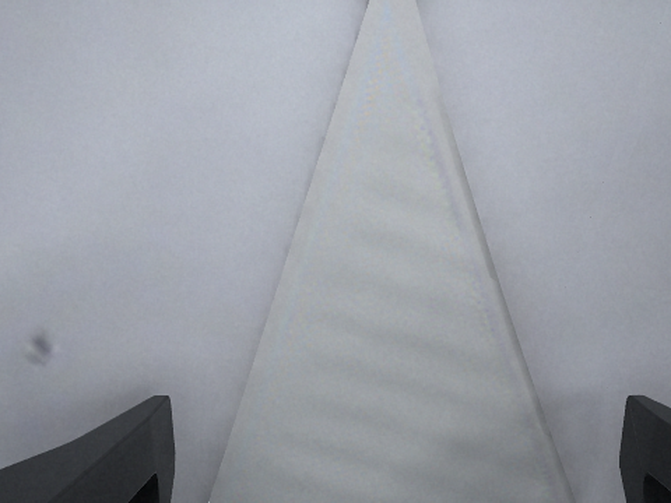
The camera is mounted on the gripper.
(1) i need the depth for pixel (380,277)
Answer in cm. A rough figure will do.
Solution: 18 cm, roughly.
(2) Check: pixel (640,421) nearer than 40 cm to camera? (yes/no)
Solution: yes
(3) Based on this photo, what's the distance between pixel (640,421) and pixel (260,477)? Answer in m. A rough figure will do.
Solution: I get 0.07 m.
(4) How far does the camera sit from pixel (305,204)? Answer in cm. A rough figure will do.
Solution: 18 cm, roughly.
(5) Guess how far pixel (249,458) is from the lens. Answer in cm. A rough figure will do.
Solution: Approximately 19 cm.
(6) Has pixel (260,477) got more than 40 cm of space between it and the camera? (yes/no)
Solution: no
